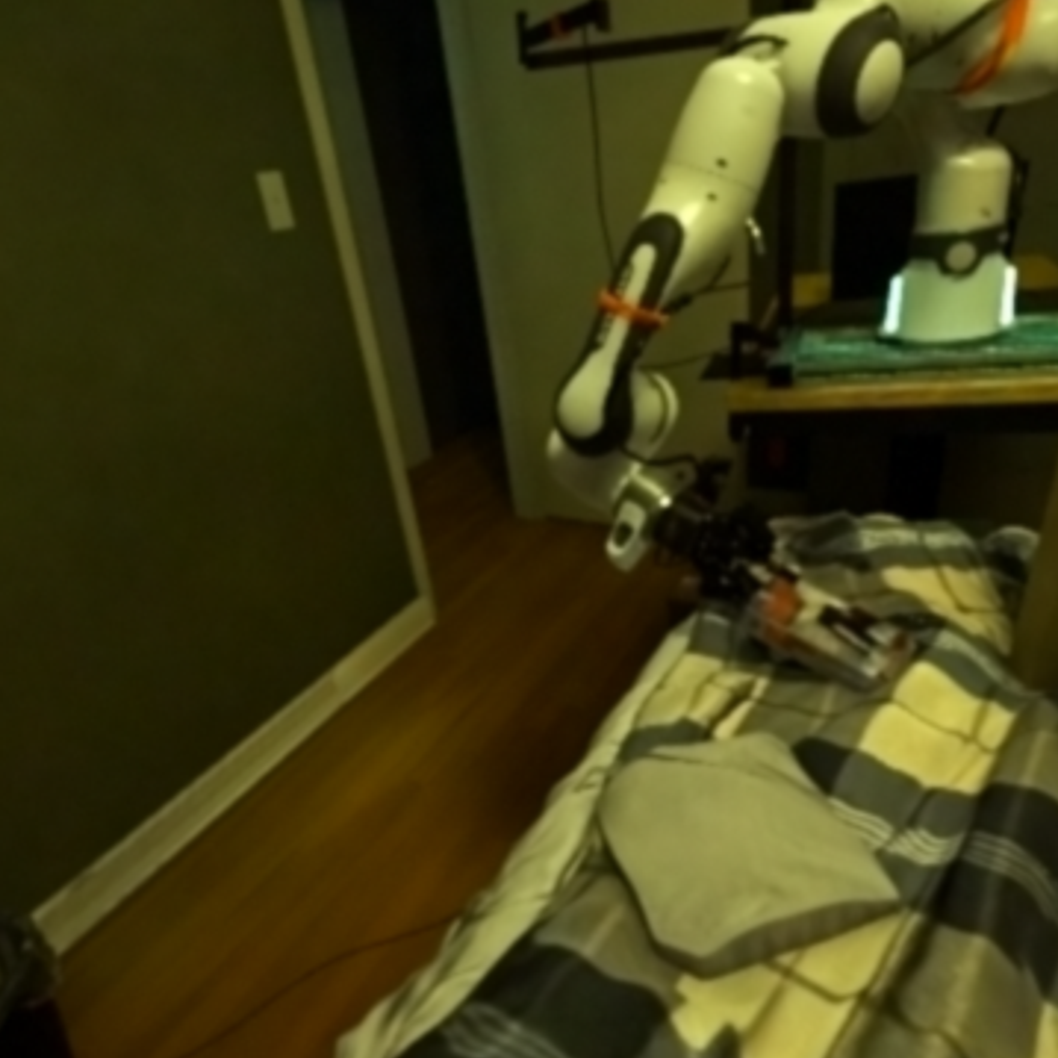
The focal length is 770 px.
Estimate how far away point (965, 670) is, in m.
0.81
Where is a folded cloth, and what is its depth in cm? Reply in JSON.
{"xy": [735, 862], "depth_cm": 57.2}
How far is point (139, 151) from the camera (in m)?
1.45
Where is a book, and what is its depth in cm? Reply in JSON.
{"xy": [859, 661], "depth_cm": 80.4}
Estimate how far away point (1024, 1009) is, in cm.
50.4
